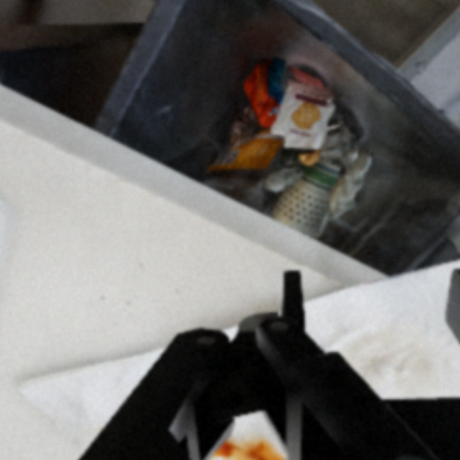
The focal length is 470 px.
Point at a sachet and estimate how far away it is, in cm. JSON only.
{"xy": [296, 108], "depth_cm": 64.6}
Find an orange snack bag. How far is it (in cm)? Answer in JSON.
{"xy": [264, 152], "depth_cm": 65.0}
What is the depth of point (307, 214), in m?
0.729
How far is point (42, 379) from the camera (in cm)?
26.3
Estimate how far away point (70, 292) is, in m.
0.243
